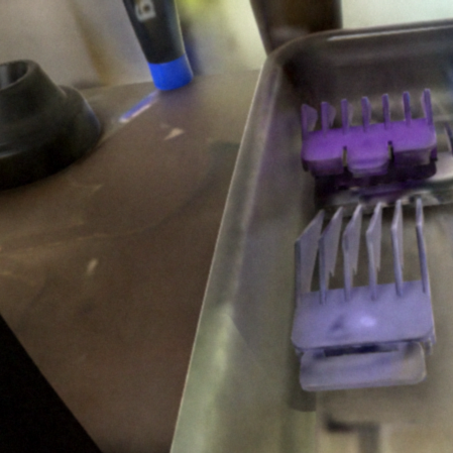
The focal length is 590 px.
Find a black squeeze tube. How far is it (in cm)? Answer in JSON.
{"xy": [152, 35], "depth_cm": 31.7}
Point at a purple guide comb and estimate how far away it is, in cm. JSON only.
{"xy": [411, 144], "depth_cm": 20.7}
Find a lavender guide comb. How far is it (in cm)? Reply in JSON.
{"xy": [368, 322], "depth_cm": 15.0}
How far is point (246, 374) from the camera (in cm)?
13.8
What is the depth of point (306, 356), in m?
0.147
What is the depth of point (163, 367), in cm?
18.5
